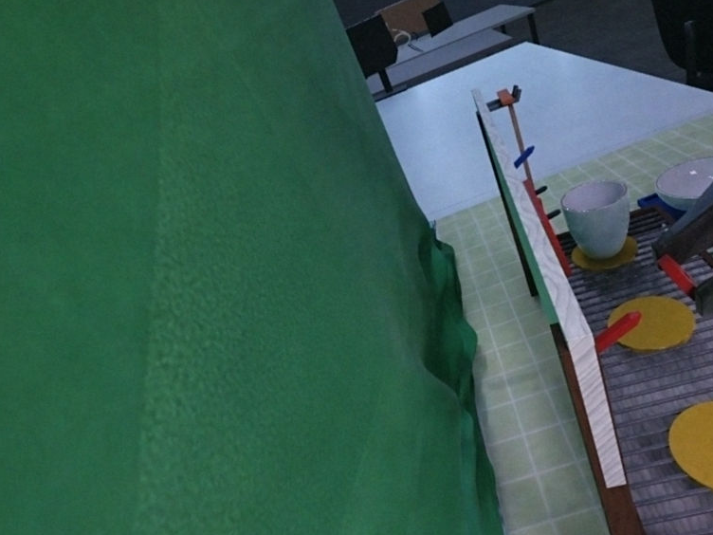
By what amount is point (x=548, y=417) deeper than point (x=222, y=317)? Roughly 26.5 cm farther from the camera.
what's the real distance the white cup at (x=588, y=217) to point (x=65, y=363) About 47.7 cm apart.
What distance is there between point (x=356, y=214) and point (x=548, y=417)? About 28.3 cm.
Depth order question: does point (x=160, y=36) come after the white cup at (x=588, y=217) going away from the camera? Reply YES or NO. NO
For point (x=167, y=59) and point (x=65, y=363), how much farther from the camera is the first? Approximately 8.5 cm.
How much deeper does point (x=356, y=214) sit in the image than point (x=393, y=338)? Roughly 5.5 cm.
